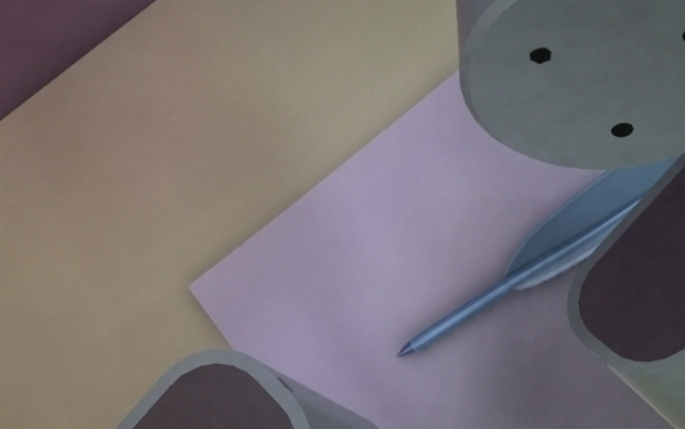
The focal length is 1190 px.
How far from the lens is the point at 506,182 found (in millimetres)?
550

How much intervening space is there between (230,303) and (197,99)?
0.106 meters

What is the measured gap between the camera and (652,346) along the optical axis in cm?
31.8

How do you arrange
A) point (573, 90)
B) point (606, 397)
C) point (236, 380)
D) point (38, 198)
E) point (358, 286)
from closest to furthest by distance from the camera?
point (573, 90) → point (236, 380) → point (606, 397) → point (358, 286) → point (38, 198)

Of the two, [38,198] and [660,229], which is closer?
[660,229]

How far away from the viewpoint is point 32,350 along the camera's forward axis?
0.589 metres

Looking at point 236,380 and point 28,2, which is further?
point 28,2

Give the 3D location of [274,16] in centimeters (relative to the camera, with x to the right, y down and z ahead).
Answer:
(-3.4, -9.9, 59.4)

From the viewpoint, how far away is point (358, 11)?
58.4 centimetres

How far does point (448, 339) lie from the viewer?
0.542m

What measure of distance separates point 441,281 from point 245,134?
0.403 ft

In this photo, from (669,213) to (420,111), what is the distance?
0.786 ft

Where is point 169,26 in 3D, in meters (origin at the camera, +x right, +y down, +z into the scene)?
(-0.088, -0.096, 0.606)

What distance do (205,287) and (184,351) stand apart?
3.2 centimetres

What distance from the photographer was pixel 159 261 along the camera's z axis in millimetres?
583

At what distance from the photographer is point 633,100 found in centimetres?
19.6

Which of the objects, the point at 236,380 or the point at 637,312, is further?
the point at 637,312

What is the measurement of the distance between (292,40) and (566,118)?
40.0 cm

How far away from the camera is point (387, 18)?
580 millimetres

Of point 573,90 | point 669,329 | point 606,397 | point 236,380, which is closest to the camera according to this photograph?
point 573,90

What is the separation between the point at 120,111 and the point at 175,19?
0.055 metres

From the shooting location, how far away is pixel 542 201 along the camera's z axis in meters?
0.545

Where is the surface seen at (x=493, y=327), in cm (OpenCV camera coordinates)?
(6.8, 5.1, 53.9)
